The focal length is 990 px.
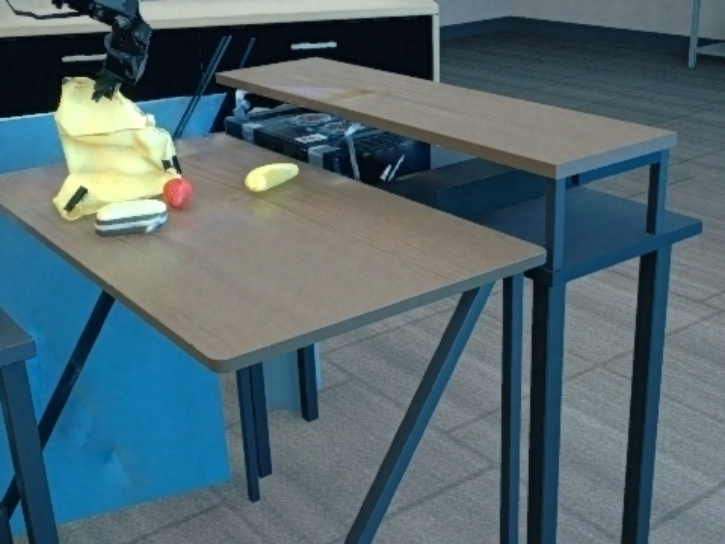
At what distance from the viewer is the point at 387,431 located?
219.0 centimetres

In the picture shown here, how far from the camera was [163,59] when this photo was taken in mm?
2611

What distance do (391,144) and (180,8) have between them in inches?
57.92

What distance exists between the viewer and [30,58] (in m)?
2.59

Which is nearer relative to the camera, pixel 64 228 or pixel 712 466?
pixel 64 228

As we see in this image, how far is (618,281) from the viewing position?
292.4cm

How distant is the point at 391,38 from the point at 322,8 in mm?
202

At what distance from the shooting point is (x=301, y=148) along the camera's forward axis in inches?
60.00

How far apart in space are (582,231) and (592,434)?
99.1cm

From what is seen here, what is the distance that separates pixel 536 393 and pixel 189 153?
0.70m

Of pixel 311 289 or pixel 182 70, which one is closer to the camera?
pixel 311 289

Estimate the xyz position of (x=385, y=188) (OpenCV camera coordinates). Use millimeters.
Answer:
(35, -125, 1468)

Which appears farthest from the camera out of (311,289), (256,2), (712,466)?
(256,2)

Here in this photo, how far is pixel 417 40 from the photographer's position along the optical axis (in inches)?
103.85

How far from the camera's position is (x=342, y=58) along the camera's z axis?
2.64 meters

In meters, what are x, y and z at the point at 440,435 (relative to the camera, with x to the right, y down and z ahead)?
(0.171, 0.360, 2.164)

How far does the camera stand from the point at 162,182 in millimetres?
1396
